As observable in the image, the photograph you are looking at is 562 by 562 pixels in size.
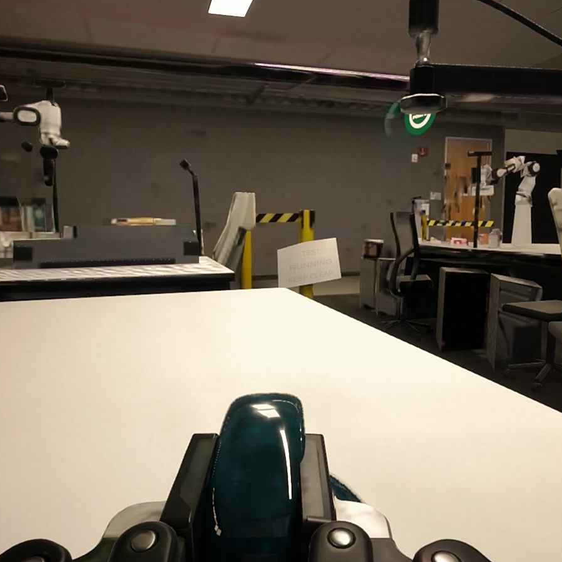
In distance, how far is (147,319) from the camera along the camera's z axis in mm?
1011

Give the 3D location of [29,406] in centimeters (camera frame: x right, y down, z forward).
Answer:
(-26.9, 13.5, 53.3)

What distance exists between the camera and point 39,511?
0.337 m

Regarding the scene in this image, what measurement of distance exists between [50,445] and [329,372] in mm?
331

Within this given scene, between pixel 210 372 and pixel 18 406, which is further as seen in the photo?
pixel 210 372

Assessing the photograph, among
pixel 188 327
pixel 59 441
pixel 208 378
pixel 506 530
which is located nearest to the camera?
pixel 506 530

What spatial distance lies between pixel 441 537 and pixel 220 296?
104.5 centimetres

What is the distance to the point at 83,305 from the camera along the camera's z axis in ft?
3.960

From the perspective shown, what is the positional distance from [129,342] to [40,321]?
1.014ft

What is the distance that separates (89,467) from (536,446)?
1.220 ft

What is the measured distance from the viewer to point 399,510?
1.074 feet

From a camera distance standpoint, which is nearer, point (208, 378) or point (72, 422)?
point (72, 422)

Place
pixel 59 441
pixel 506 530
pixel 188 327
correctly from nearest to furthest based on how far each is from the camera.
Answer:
pixel 506 530, pixel 59 441, pixel 188 327

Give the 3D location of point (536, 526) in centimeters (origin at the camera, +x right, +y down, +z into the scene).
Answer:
(16.2, 15.5, 30.7)

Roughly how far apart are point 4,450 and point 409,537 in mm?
345

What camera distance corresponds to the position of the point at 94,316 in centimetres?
104.9

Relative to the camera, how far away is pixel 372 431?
17.84 inches

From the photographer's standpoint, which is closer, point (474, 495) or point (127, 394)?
point (474, 495)

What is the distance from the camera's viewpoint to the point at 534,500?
1.099ft

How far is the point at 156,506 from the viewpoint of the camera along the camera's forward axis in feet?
0.364

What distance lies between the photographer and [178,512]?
0.105 m

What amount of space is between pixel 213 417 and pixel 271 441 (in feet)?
1.260

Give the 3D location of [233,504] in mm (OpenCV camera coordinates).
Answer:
(-11, 51, 112)
